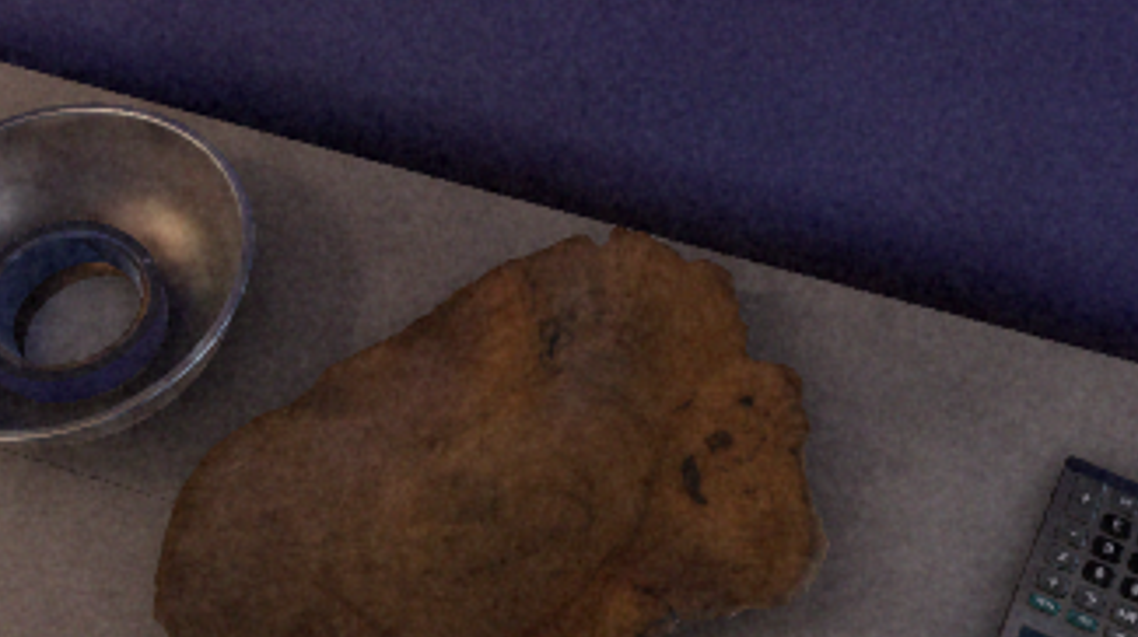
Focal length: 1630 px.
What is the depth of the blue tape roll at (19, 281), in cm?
88.8
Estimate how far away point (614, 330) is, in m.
0.831
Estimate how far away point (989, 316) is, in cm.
92.5
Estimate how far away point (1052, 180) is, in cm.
81.1
